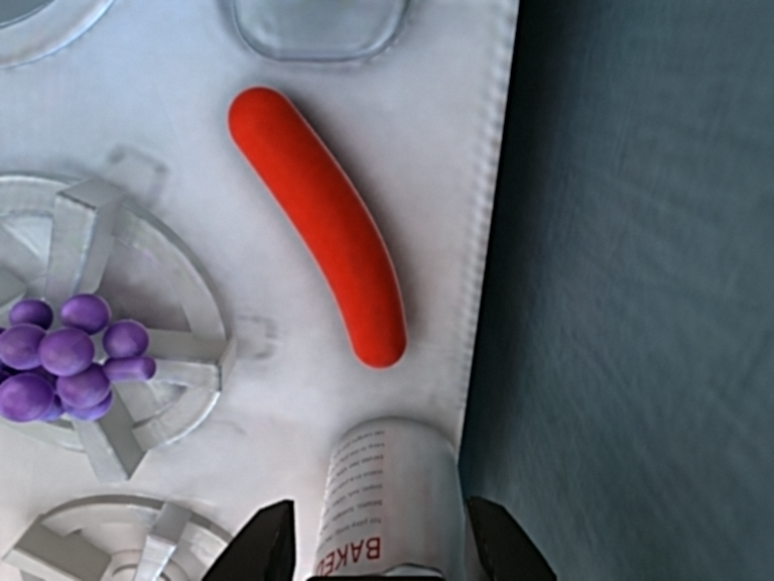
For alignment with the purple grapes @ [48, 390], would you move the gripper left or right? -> It's left for the purple grapes @ [48, 390].
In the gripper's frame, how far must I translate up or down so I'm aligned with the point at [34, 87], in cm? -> You'd move 14.1 centimeters up.
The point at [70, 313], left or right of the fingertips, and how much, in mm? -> It's 109 millimeters left.
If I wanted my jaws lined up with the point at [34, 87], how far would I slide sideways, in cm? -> Should be 11.8 centimeters left.
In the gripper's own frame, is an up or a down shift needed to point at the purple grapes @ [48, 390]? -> Move the gripper up.
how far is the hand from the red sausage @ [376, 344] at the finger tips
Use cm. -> The red sausage @ [376, 344] is 6.0 centimeters away.
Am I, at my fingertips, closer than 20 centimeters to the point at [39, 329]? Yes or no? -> Yes
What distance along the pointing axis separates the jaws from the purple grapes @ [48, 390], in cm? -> Around 2.0 centimeters to go.
